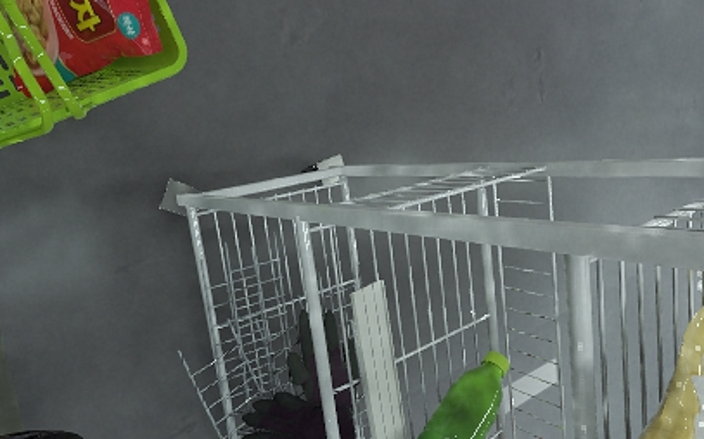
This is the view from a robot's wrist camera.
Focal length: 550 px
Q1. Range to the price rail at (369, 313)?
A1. ~21.4 inches.

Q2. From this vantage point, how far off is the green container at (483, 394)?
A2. ~23.4 inches.

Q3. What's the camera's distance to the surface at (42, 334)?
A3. ~27.7 inches.

